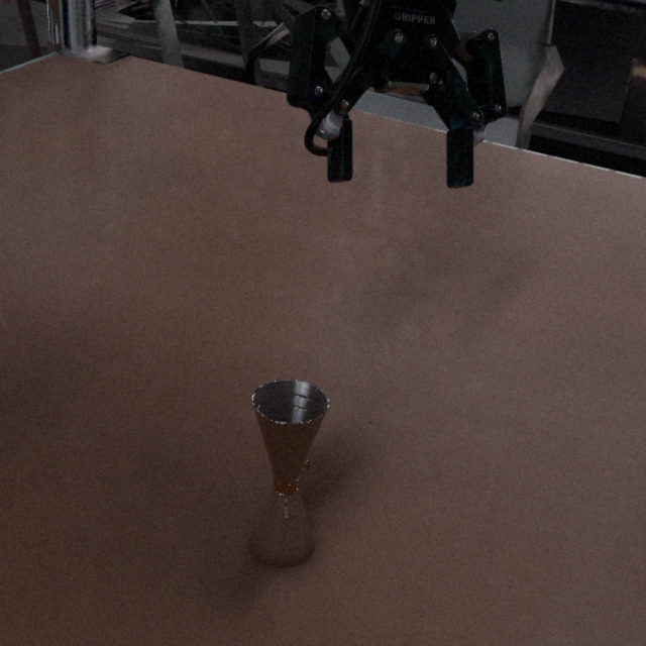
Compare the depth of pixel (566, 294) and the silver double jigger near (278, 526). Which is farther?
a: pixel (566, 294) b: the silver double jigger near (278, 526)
a
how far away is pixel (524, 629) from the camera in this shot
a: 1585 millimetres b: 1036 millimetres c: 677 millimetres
c
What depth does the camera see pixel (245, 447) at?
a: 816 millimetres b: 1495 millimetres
a
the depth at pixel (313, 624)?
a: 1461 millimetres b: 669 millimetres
b
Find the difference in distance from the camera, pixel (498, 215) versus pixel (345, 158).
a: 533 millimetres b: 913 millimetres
a
